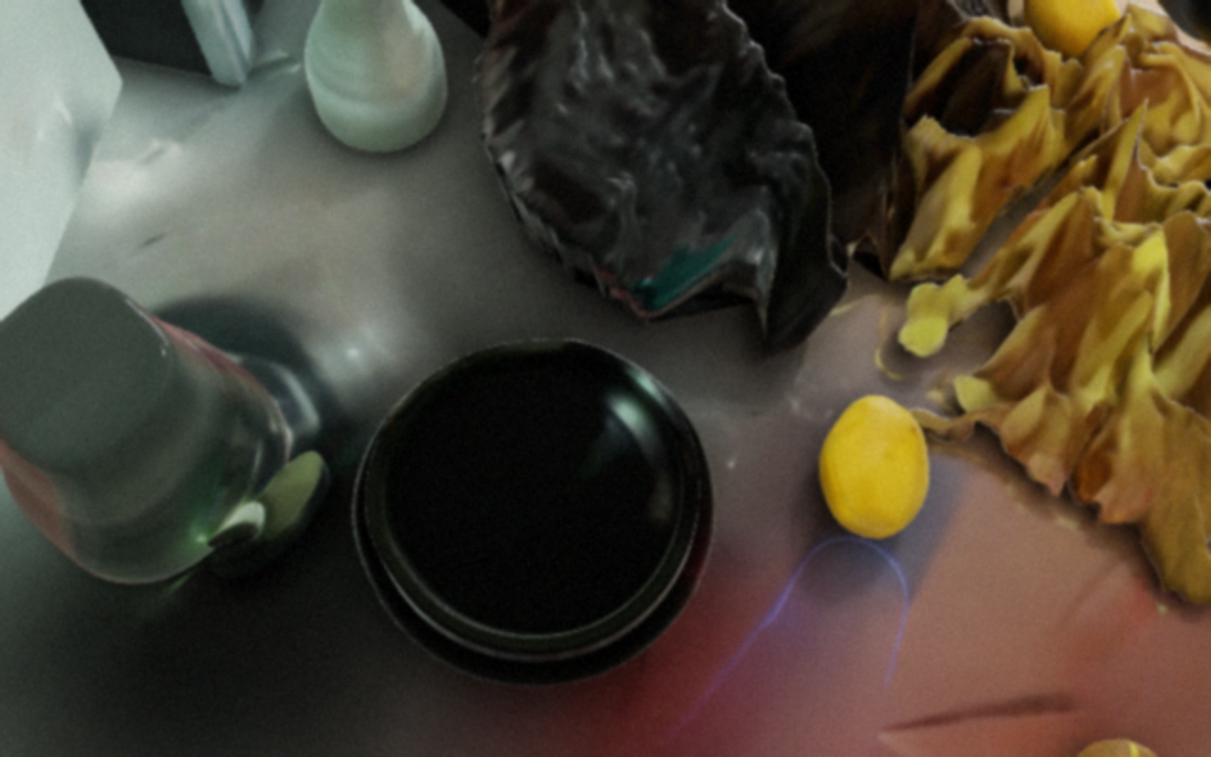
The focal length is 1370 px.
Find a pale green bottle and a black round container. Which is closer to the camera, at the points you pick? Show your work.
Pale green bottle: pixel (392, 46), depth ≈ 74.1 cm
Black round container: pixel (526, 447), depth ≈ 66.2 cm
Depths: 66.2 < 74.1
Closer to the camera: black round container
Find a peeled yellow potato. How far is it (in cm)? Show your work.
Pixel: (882, 502)
Edge pixels: (819, 466), (929, 466)
Apparent size = 929 - 819 = 110 px
Actual size ≈ 5.6 cm
Depth = focal length * actual size / apparent size = 1370 * 5.6 / 110 = 69.7 cm
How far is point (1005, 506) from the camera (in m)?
0.74
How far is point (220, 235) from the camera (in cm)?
79.0
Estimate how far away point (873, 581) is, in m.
0.73
